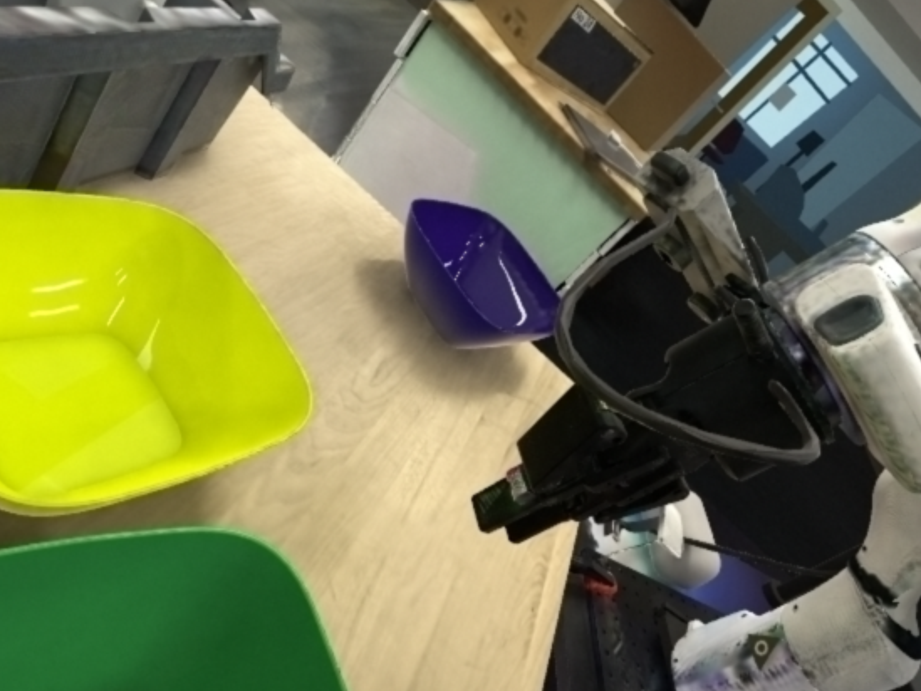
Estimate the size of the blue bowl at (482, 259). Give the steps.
Real size: about 19.7 cm
Edge pixels: (417, 199), (518, 343)
Apparent size = sqrt((518 - 417)^2 + (343 - 199)^2) = 176 px
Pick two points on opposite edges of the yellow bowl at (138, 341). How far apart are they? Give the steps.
Real size: about 19.0 cm
Edge pixels: (10, 189), (148, 492)
Apparent size = sqrt((148 - 10)^2 + (492 - 189)^2) = 333 px
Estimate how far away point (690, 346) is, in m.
0.308
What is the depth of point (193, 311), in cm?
45.1
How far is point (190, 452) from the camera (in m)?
0.421
